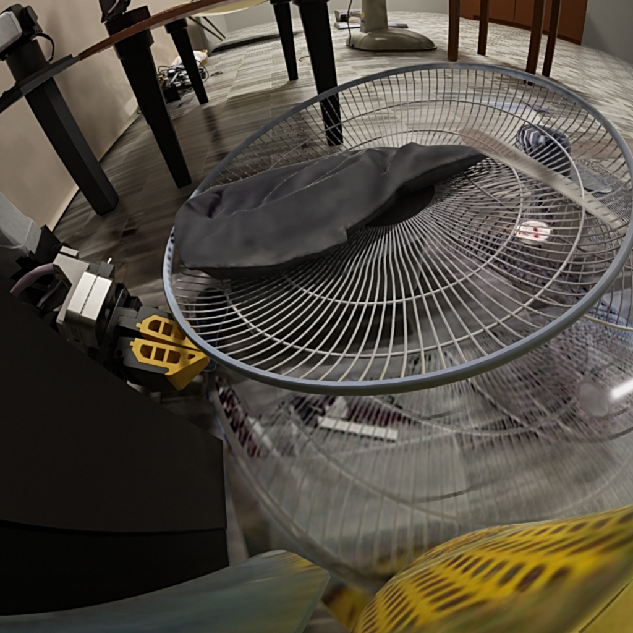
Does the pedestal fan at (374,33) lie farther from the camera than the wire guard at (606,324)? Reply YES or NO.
YES

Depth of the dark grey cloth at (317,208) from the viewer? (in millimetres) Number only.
286

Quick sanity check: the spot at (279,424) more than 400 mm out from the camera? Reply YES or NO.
NO

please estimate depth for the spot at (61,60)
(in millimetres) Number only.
302

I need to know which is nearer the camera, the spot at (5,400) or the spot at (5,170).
spot at (5,400)

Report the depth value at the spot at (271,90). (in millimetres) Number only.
770

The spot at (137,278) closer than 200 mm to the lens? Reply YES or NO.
NO

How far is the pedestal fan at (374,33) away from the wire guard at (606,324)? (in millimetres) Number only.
1364

